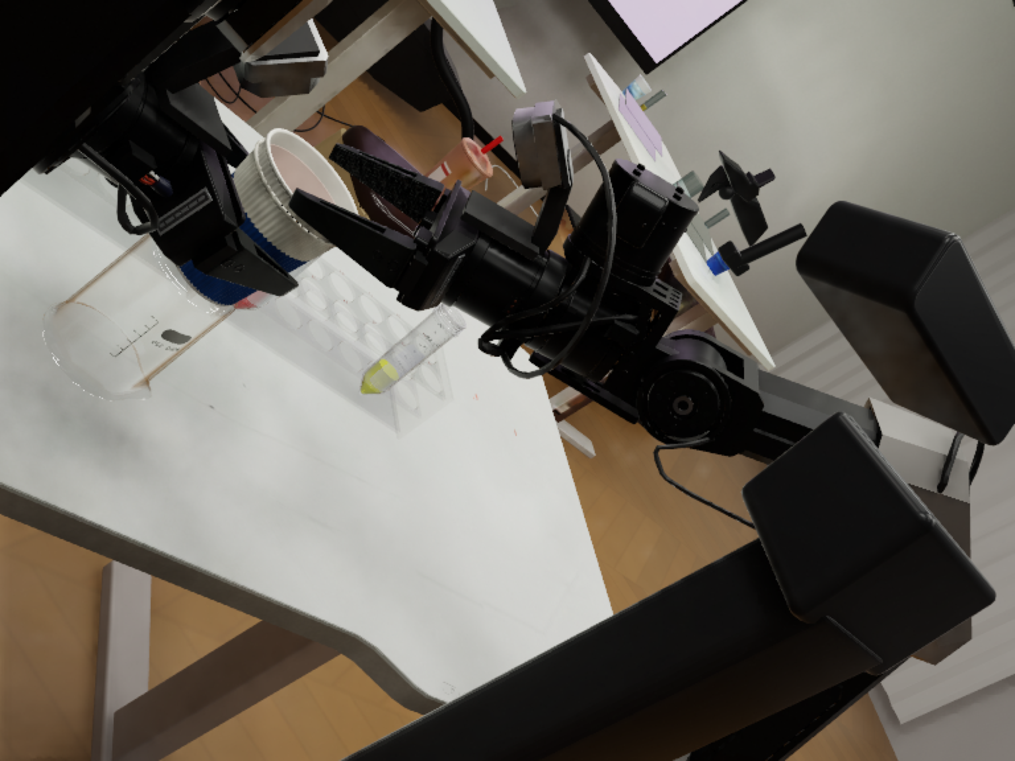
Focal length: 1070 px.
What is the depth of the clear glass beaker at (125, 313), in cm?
65.1
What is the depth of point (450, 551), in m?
0.950
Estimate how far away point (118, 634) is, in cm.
146.1
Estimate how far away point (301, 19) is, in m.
0.260
